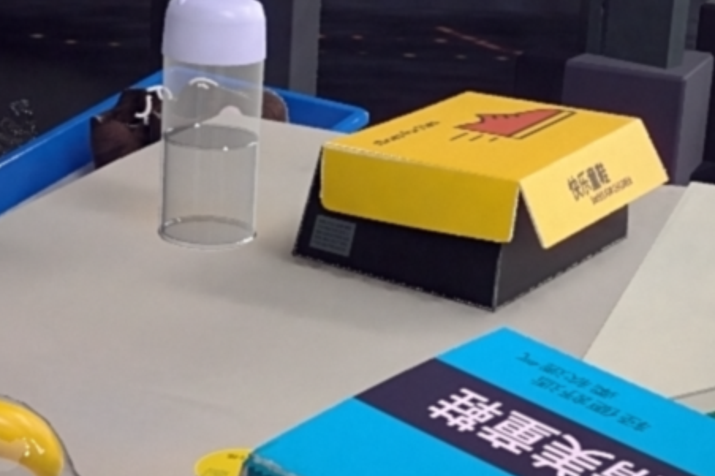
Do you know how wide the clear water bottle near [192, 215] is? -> 6.1 centimetres.
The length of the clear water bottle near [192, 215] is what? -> 11.8 centimetres.
